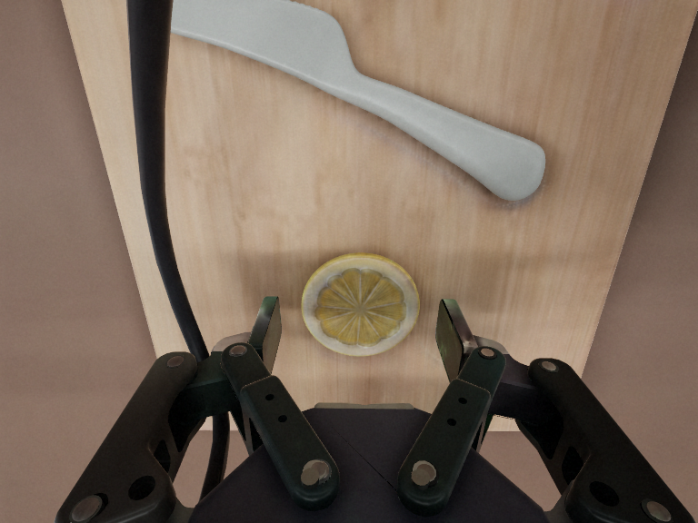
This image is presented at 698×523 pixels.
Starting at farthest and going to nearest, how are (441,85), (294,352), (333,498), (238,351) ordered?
(294,352)
(441,85)
(238,351)
(333,498)

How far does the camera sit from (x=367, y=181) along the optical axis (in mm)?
168

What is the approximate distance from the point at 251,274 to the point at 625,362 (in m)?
0.23

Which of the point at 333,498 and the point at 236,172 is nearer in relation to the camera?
the point at 333,498

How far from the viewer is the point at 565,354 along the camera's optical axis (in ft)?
0.68

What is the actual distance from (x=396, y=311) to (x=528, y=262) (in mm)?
69

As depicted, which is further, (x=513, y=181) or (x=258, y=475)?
(x=513, y=181)

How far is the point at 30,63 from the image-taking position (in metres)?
0.17

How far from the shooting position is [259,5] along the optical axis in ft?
0.46

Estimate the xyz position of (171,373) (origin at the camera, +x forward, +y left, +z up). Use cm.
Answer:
(12.0, 5.7, -3.6)

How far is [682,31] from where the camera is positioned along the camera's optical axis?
0.472 feet

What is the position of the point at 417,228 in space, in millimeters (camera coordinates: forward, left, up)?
(178, -32, 16)

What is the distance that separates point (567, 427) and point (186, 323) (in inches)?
5.28

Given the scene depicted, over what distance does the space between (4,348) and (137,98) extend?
0.25m

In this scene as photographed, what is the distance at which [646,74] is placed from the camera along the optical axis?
0.492 ft

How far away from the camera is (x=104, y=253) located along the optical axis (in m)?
0.21

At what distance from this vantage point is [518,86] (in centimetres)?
15.2

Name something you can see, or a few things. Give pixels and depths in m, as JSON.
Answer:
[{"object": "grey knife", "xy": [292, 50], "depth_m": 0.144}]
